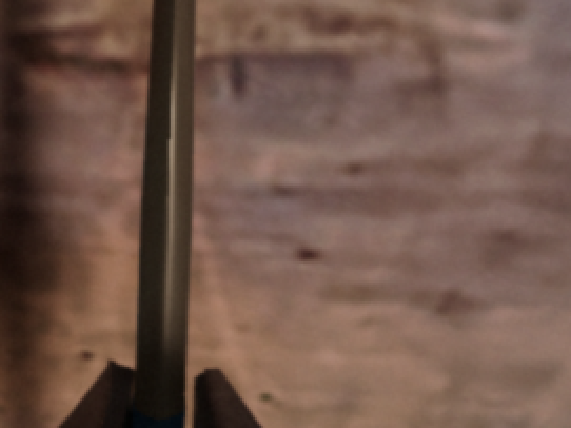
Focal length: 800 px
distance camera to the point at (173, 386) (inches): 5
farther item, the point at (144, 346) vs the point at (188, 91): point at (144, 346)
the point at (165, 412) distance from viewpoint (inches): 5
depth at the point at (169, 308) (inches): 5
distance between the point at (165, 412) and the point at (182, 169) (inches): 2
